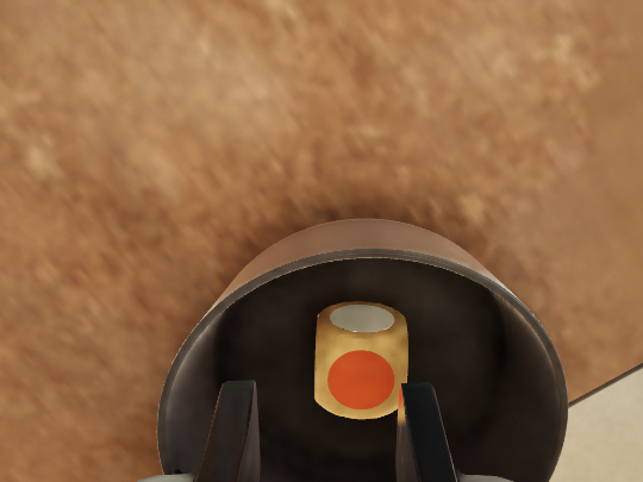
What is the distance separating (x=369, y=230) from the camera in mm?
166

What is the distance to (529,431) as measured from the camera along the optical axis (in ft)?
0.569

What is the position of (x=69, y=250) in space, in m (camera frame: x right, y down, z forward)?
(-0.062, 0.002, 0.192)

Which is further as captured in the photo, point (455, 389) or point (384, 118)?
point (455, 389)

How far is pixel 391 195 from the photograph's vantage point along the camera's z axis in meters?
0.185

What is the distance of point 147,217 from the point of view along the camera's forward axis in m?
0.189

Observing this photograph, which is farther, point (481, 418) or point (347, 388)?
point (481, 418)

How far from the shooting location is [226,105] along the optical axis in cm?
17.9

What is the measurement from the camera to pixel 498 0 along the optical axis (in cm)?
17.0

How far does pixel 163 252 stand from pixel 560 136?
9.8 cm

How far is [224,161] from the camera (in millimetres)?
184

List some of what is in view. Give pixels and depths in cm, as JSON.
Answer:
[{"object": "wooden coloured die", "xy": [354, 355], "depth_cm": 17.2}]

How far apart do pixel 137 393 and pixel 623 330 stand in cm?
12.6

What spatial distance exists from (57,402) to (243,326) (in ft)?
0.182

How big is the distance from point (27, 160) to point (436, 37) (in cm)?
9.9

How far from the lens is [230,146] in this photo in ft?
0.599

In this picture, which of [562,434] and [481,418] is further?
[481,418]

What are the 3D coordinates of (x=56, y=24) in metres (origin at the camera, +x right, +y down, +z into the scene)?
(-0.059, -0.048, 0.175)
